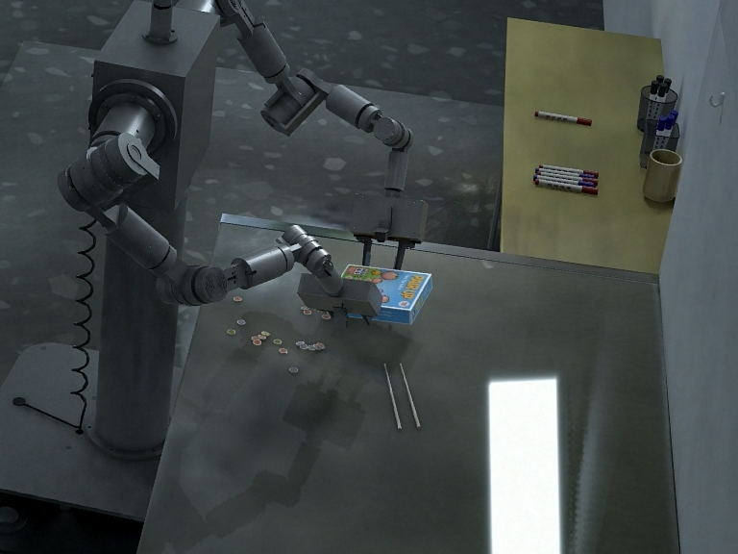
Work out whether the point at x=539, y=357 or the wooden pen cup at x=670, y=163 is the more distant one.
wooden pen cup at x=670, y=163
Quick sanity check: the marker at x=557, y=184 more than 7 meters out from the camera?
No.
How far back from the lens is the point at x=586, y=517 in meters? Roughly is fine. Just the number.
4.0
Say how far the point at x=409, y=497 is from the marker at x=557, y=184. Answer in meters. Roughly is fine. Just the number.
1.3
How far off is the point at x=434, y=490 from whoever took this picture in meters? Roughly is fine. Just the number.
4.0
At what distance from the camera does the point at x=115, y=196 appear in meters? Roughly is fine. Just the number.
3.8
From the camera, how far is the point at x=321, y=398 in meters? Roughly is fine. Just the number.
4.2
